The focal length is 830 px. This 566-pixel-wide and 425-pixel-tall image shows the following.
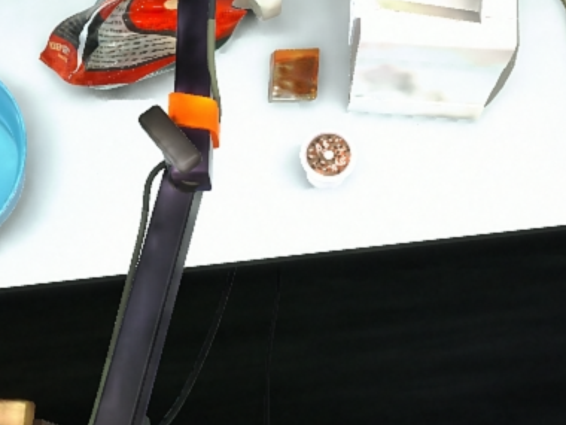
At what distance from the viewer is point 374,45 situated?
2.012 ft

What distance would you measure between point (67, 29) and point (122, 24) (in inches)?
2.64

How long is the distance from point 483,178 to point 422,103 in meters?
0.084

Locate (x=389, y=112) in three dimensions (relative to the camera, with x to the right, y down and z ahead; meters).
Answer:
(0.094, -0.088, 0.727)

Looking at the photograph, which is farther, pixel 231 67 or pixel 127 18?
pixel 231 67

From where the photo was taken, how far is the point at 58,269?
69.9cm

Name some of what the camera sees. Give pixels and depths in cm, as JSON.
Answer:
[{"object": "white box", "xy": [463, 66], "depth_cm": 63.7}]

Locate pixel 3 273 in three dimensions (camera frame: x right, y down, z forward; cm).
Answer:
(-23.1, 5.0, 69.9)

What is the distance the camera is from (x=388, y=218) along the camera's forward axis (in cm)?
70.7

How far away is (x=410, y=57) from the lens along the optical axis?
62.6cm

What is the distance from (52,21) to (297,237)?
304 mm

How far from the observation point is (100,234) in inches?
27.83

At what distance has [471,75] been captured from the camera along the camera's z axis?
65.0 cm

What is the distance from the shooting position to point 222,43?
737 mm

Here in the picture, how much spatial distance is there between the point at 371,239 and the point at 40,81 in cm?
32.7

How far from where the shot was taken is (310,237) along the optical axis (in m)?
0.703

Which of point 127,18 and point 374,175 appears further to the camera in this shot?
point 374,175
